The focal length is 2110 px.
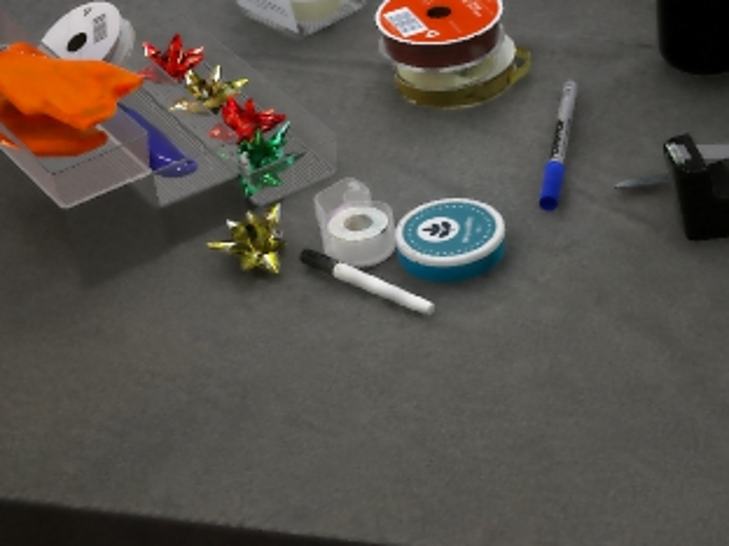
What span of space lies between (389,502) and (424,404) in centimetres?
9.4

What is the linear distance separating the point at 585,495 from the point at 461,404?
12.1 centimetres

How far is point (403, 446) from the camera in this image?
4.384ft

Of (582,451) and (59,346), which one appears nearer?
(582,451)

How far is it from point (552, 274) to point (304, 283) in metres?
0.175

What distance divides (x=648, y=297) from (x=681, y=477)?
0.185 metres

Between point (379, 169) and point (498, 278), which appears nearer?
point (498, 278)

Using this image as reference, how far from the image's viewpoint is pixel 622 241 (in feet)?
4.882

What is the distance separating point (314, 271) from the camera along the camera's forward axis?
1502 millimetres

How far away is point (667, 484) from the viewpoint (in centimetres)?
127.9

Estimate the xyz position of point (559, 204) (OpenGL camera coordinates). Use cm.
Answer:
(14.2, 5.0, -153.5)

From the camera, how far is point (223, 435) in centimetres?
136.7

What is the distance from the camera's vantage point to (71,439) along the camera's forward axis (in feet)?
4.530

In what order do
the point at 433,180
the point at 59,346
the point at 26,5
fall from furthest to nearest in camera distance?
the point at 26,5, the point at 433,180, the point at 59,346

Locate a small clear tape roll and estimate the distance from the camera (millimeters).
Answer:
[372, 236], 1493 millimeters

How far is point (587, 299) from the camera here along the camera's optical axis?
1438mm

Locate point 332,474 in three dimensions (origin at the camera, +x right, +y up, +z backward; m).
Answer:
(-0.020, -0.126, -1.323)

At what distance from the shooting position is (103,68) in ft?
5.047
